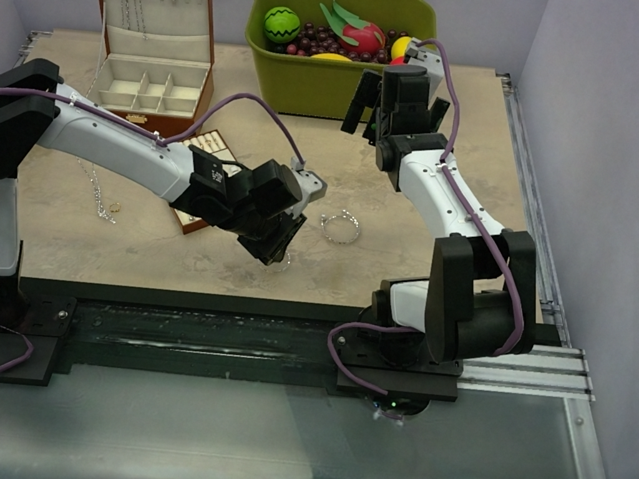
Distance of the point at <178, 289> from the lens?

1.01 m

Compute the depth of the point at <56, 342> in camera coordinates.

0.91 m

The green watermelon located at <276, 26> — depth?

1.27 m

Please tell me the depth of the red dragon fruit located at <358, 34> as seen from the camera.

1.28 m

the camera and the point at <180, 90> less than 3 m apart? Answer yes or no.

yes

